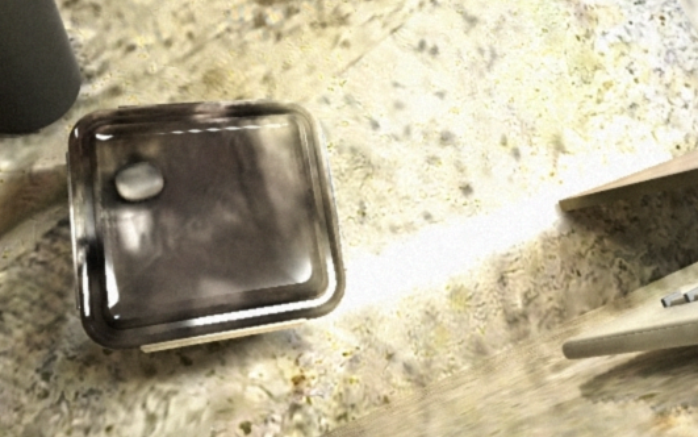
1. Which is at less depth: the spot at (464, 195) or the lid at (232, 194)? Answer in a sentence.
Looking at the spot at (464, 195) and the lid at (232, 194), the camera sits closer to the lid at (232, 194).
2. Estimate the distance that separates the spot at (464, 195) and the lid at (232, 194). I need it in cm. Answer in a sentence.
The spot at (464, 195) and the lid at (232, 194) are 17.3 centimetres apart.
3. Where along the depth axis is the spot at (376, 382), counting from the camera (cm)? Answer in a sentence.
The camera is separated from the spot at (376, 382) by 37.4 centimetres.
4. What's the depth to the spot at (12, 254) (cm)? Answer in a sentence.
The photo places the spot at (12, 254) at a depth of 35.7 centimetres.
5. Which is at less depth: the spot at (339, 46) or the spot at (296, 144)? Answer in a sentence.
Of the spot at (339, 46) and the spot at (296, 144), the one in front from the camera's view is the spot at (296, 144).
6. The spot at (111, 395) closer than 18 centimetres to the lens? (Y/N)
N
